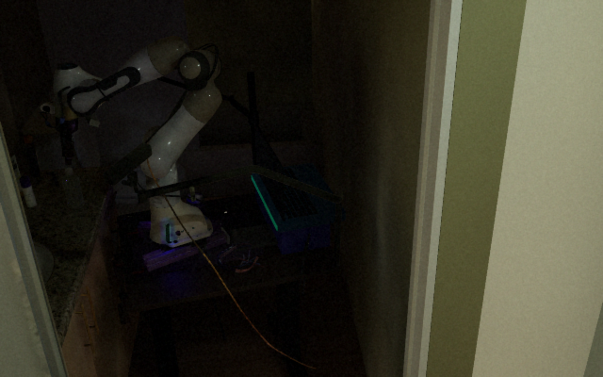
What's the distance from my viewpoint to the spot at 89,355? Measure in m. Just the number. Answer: 2.29
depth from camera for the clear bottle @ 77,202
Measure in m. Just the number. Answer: 2.49
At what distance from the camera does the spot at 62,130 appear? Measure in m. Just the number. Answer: 2.29
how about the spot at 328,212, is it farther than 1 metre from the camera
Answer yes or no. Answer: yes
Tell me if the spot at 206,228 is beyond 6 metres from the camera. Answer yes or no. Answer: no
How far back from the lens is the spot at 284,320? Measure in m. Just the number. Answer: 2.76
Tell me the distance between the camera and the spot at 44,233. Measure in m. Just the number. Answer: 2.37
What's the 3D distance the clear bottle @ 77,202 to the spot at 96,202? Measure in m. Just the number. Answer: 0.08
